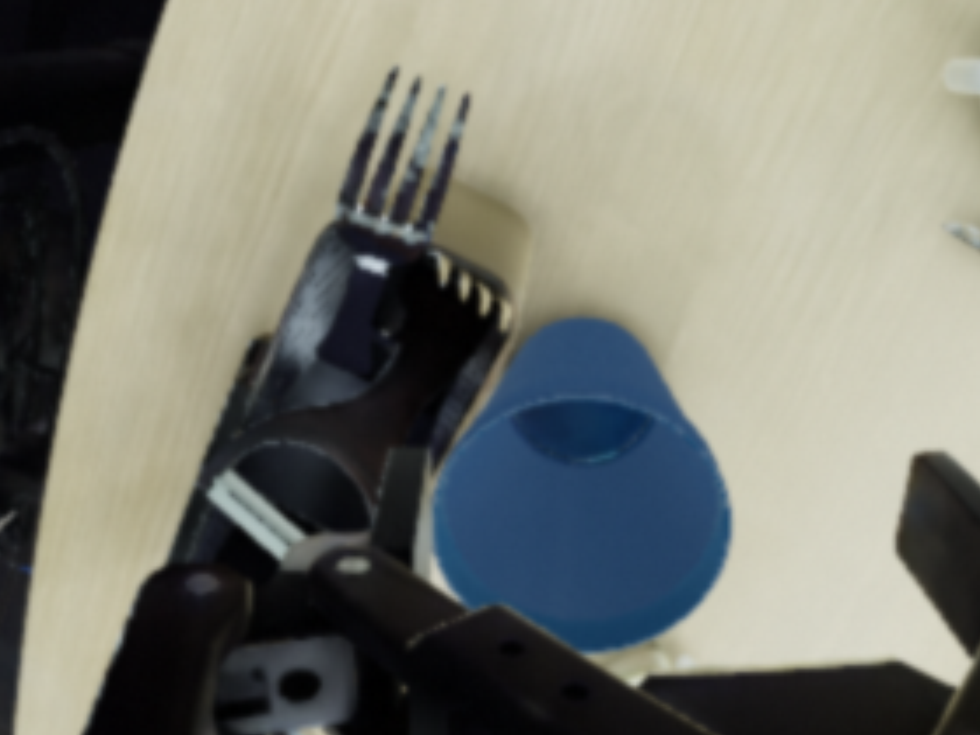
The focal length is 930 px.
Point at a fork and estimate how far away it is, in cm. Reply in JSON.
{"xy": [397, 250], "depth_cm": 24.0}
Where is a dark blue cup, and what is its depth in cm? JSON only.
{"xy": [631, 547], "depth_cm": 30.9}
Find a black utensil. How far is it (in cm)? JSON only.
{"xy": [330, 428], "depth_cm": 26.9}
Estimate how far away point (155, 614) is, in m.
0.098
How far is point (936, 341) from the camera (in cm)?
35.4
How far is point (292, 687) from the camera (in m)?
0.108
